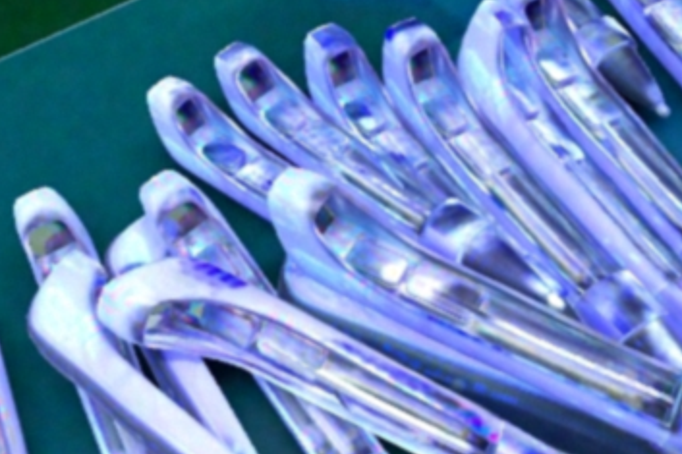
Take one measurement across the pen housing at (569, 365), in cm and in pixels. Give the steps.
Real span ≈ 2.3 cm
Edges: (554, 395), (589, 327)
Span in the image = sqrt((589 - 554)^2 + (395 - 327)^2) = 76 px
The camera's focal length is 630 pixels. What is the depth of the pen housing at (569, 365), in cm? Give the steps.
Distance from the camera = focal length * real span / span in the image = 630 * 2.3 / 76 = 19.1 cm
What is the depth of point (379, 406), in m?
0.204
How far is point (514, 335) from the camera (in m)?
0.195
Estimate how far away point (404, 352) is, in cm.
20.9
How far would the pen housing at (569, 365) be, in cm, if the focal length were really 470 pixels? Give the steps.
Distance from the camera = focal length * real span / span in the image = 470 * 2.3 / 76 = 14.2 cm
